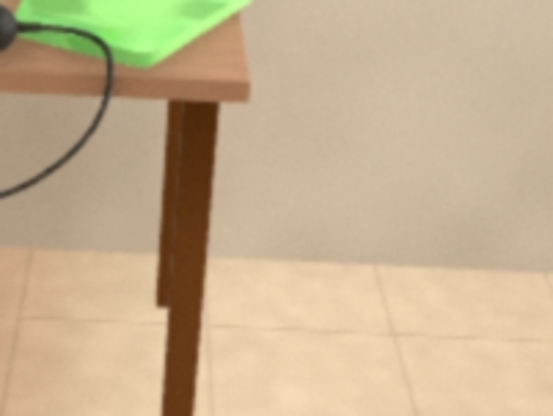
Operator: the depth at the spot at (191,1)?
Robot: 4.6 ft
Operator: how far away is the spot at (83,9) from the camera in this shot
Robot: 4.4 ft
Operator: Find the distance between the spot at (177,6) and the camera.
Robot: 4.5 ft
